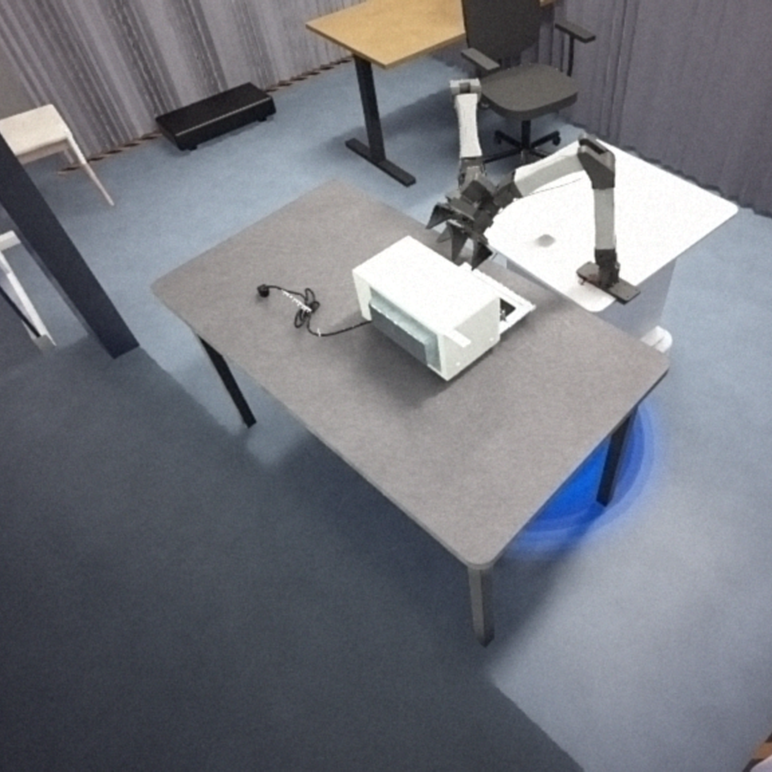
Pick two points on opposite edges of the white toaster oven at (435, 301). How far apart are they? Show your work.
True span ≈ 40.1 cm
Edges: (376, 256), (492, 344)
Span in the image = √((492 − 376)² + (344 − 256)²) = 146 px
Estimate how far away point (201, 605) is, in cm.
209.1
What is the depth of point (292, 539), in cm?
222.7
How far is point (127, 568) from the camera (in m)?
2.188
